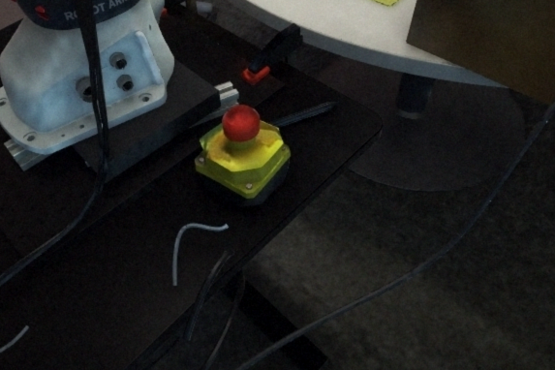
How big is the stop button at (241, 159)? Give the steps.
Real size ≈ 10.2 cm
Endpoints: (211, 192), (274, 126)
Apparent size = √((274 − 211)² + (192 − 126)²) = 91 px
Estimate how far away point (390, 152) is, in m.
1.488
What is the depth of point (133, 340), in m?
0.428
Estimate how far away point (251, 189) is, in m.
0.470
